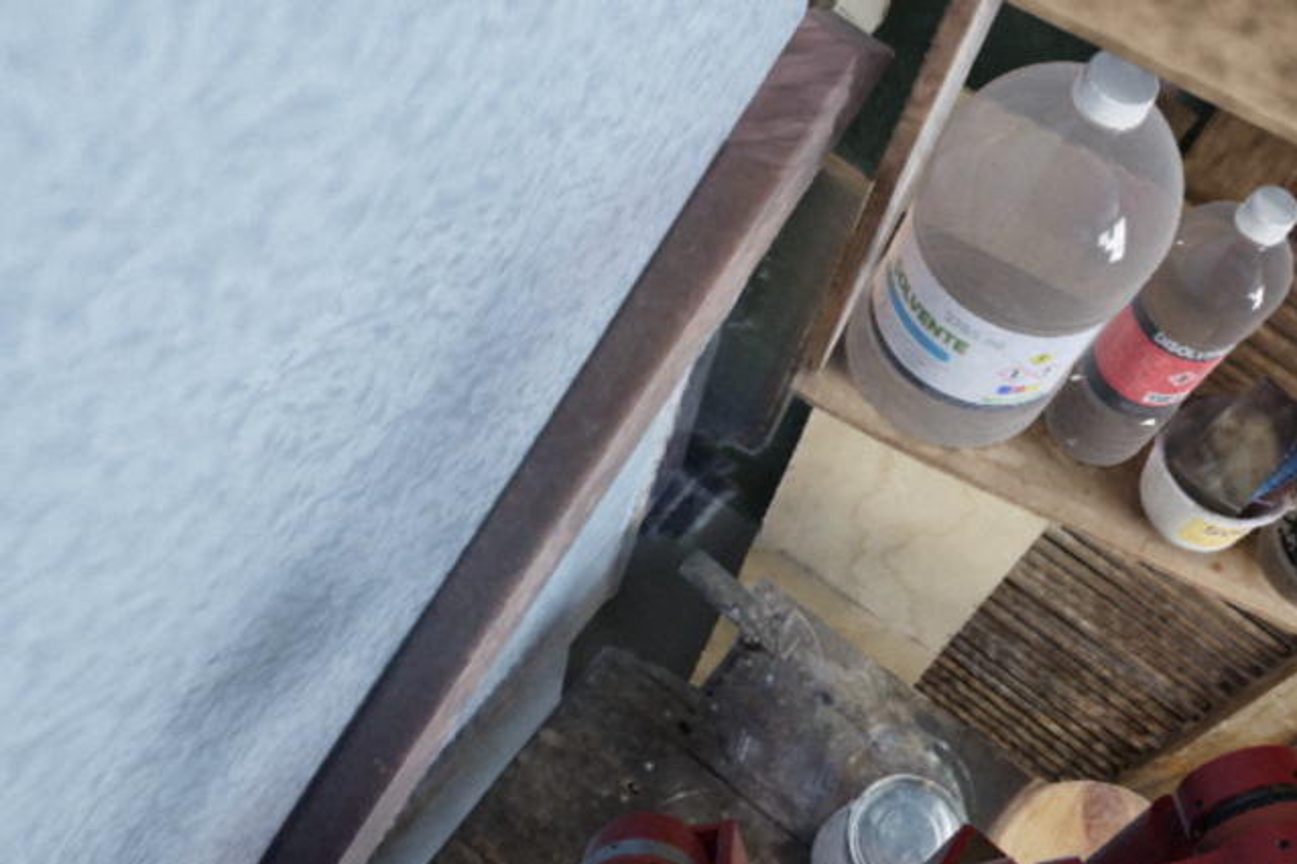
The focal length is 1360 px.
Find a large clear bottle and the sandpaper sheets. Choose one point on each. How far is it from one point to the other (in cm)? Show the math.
Large clear bottle: pixel (974, 362), depth: about 87.0 cm
Sandpaper sheets: pixel (1212, 480), depth: about 93.4 cm
Offset across the image: about 18.8 cm
Depth offset = 93.4 - 87.0 = 6.4 cm
Total distance = sqrt(offset across the image^2 + depth offset^2) = sqrt(18.8^2 + 6.4^2) = 19.9 cm
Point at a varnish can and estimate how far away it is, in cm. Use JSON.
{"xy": [838, 862], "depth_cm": 110.9}
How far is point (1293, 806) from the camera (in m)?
0.54
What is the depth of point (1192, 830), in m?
0.57
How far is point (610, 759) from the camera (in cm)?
121.2
